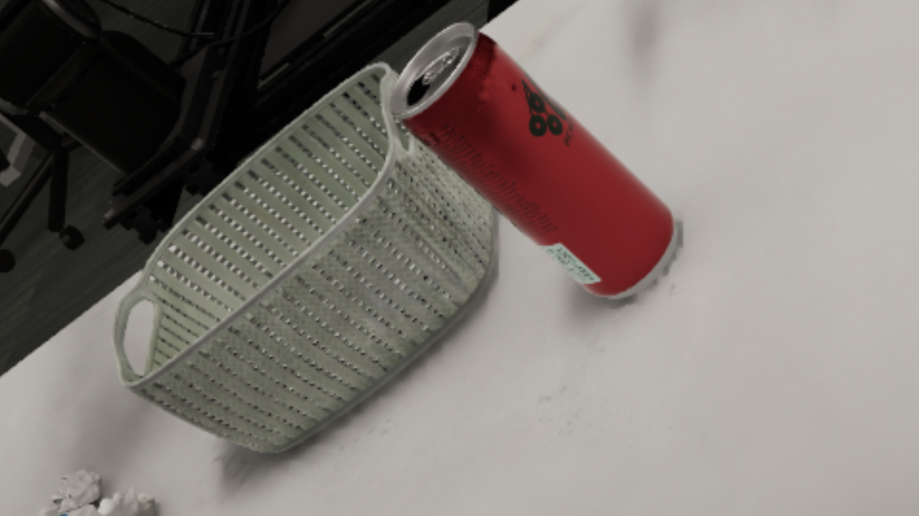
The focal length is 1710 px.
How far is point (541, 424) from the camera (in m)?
0.800
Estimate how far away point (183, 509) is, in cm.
100.3
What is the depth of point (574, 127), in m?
0.788
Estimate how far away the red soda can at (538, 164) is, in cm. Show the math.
Physical size ≈ 15.3 cm
Edges: (416, 54), (659, 272)
Size in the image = √((659 − 416)² + (272 − 54)²) = 326 px
Distance = focal length × physical size / size in the image = 1710 × 15.3 / 326 = 80.3 cm
